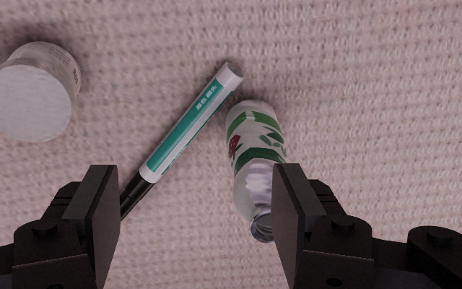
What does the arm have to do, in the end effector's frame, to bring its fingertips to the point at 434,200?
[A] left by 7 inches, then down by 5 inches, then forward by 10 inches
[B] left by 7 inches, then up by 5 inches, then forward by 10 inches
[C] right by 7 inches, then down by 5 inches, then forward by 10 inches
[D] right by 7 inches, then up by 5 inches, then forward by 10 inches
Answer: C
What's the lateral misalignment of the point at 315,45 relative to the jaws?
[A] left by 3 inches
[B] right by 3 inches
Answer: B
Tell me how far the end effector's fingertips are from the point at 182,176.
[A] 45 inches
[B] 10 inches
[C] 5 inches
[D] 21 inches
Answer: B
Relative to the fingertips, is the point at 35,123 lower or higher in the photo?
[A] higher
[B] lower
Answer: A
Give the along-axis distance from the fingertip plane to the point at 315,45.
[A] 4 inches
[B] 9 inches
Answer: B
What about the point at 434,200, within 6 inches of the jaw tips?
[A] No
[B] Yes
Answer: A
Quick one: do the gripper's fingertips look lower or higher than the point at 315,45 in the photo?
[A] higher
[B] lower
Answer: B
